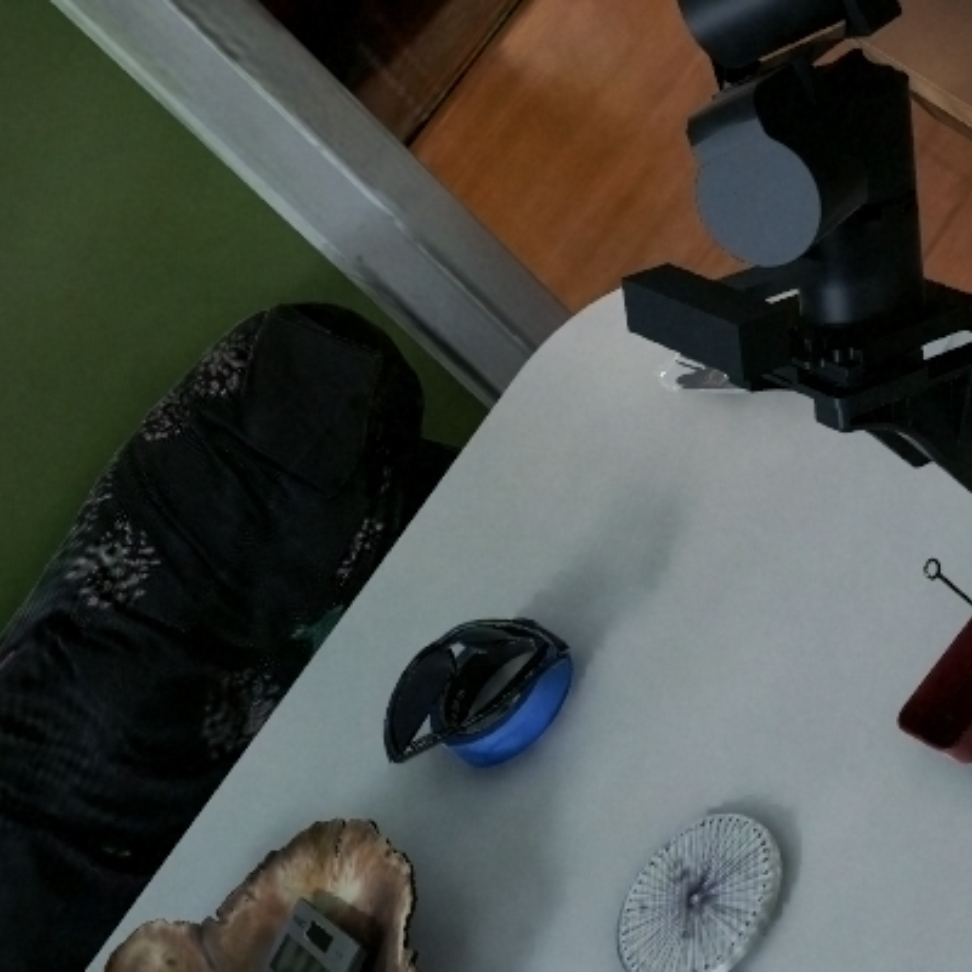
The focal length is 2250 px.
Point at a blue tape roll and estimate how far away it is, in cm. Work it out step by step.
Position in the image: (530, 710)
Edges: (463, 760), (570, 683)
Size in pixels = sqrt((570 - 463)^2 + (760 - 683)^2) = 132 px
True size ≈ 8.0 cm
Distance = focal length * true size / size in pixels = 2250 * 8.0 / 132 = 136.4 cm
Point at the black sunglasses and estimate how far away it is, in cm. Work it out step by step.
Position in the image: (411, 686)
Edges: (435, 639), (488, 716)
Size in pixels = sqrt((488 - 435)^2 + (716 - 639)^2) = 93 px
True size ≈ 5.8 cm
Distance = focal length * true size / size in pixels = 2250 * 5.8 / 93 = 140.3 cm
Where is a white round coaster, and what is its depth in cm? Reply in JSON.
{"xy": [725, 888], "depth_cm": 115.8}
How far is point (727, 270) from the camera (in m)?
3.055
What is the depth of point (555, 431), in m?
1.567
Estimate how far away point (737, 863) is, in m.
1.163
